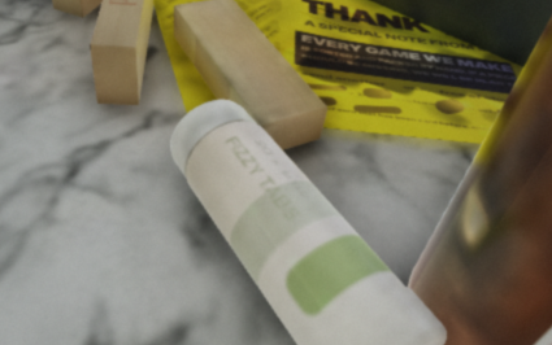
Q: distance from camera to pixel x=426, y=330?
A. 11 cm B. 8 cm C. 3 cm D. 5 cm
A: A
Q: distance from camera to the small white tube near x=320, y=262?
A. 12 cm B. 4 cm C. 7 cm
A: A
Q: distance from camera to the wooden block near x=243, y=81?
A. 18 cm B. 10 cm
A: A
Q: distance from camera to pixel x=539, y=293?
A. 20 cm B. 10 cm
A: B
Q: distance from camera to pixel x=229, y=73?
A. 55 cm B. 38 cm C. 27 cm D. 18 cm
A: D
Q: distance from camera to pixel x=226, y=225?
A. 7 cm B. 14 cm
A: B
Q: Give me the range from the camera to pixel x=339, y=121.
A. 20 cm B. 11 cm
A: A
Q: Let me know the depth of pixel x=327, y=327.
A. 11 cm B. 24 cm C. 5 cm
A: A
